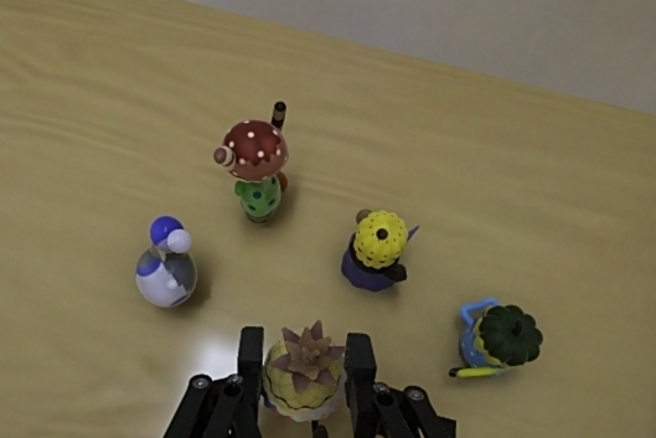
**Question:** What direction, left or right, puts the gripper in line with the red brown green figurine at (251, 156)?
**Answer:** Left

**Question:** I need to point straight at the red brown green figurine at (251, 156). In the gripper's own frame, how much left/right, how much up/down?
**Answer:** Left 0.022 meters; up 0.053 meters

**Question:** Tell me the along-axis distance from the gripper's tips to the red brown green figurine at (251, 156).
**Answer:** About 0.060 meters

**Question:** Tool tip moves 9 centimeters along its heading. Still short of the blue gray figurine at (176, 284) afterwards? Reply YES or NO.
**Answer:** NO

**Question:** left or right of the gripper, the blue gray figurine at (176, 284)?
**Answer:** Left

